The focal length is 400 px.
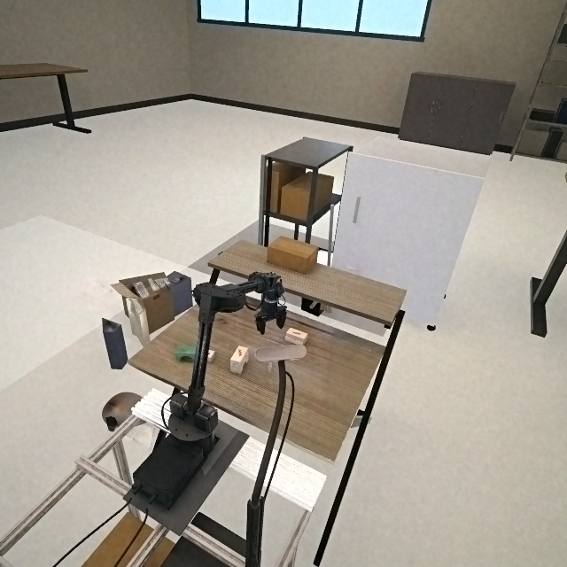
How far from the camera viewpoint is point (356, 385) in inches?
43.80

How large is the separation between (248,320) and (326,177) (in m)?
1.39

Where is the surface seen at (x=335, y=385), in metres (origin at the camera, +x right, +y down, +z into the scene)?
(0.142, 0.281, 1.107)

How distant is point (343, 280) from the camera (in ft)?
4.34

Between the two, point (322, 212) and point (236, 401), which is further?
point (322, 212)

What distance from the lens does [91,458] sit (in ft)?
3.03

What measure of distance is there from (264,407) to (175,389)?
54.4 centimetres

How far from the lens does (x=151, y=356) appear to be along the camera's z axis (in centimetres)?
115.5

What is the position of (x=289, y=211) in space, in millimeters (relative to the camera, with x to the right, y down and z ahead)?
(33, -408, 2277)

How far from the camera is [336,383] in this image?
1116 mm

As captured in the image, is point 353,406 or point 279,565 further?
point 353,406

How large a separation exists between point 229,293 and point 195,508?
43.9 cm

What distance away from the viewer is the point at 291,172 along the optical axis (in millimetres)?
2326

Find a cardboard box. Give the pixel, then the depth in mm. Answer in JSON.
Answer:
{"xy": [277, 255], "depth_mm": 1349}

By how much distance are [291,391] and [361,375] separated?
21.6 cm

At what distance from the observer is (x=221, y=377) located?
1.10 m

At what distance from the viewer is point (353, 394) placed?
1.08m
